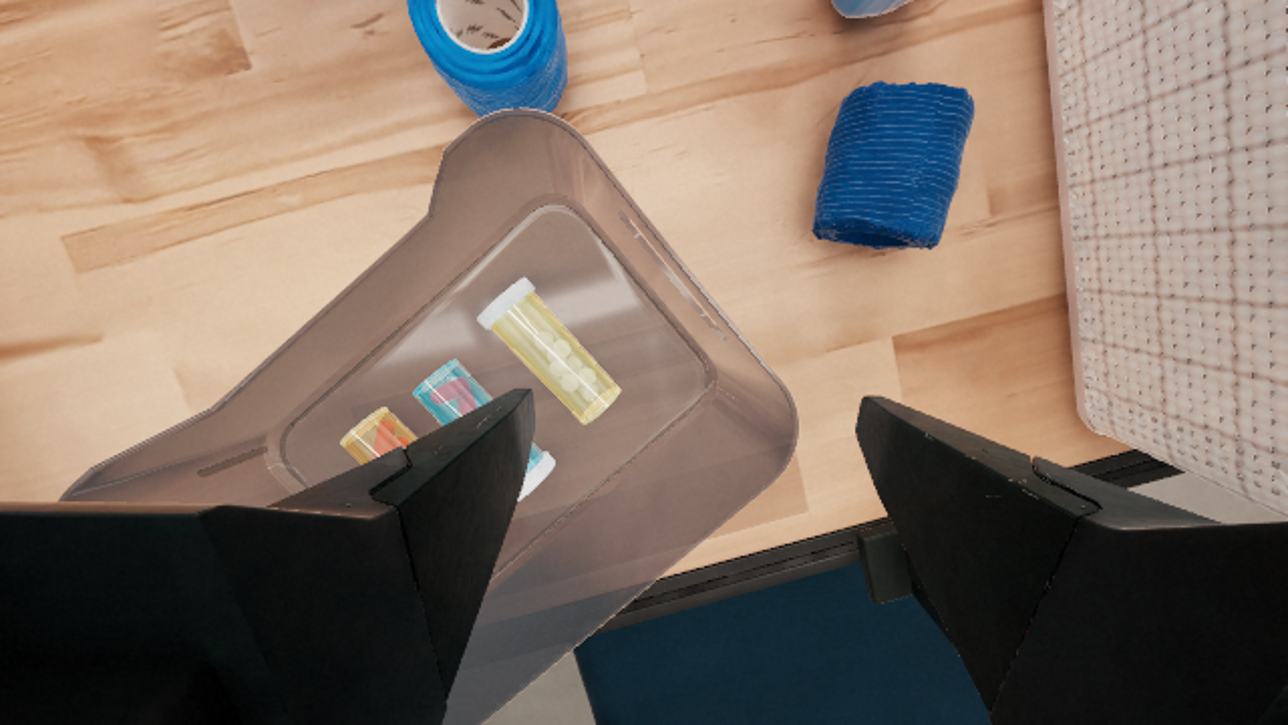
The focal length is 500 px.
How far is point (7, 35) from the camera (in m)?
0.194
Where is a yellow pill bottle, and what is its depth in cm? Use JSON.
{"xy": [584, 387], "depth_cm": 20.5}
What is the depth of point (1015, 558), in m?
0.068
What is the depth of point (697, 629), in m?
0.464
